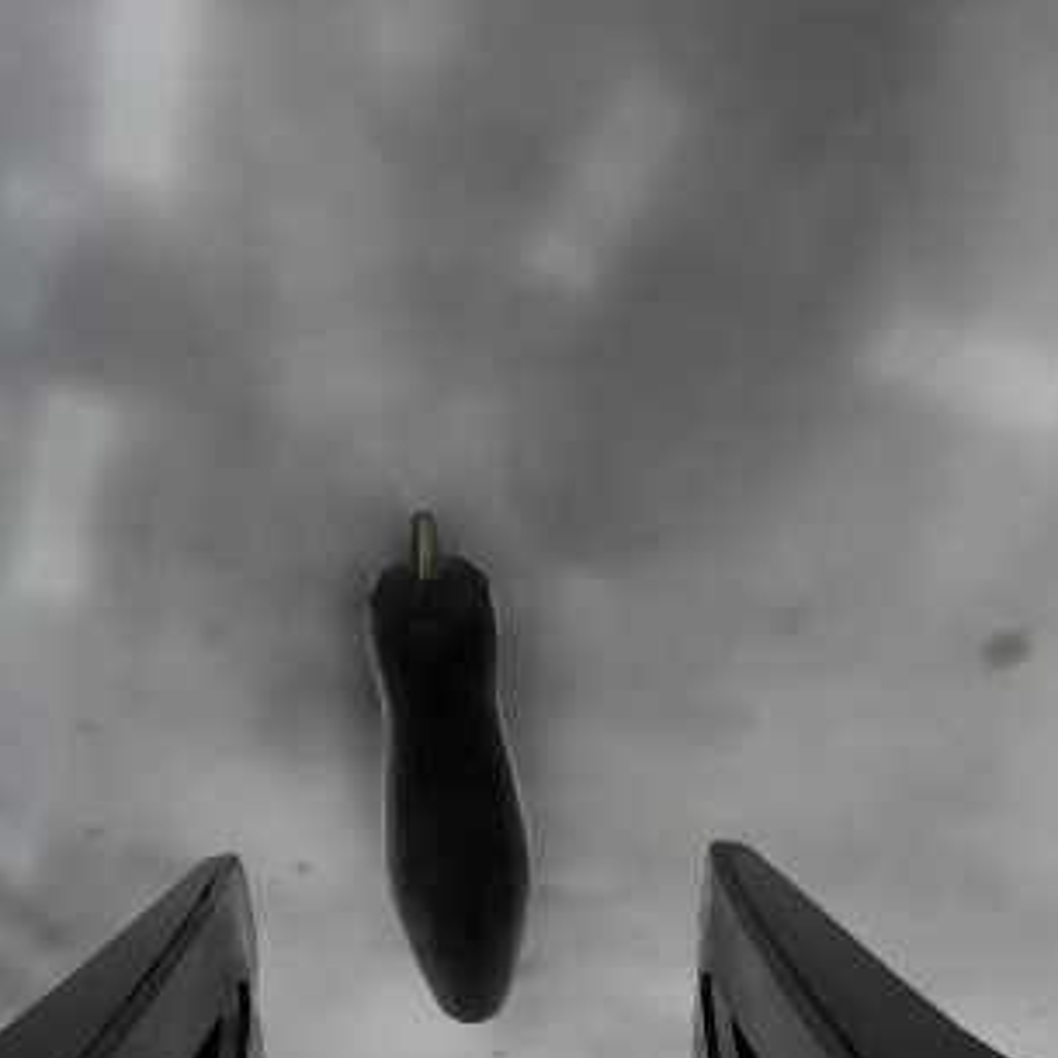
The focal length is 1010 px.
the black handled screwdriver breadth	0.018 metres
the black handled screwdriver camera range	0.142 metres
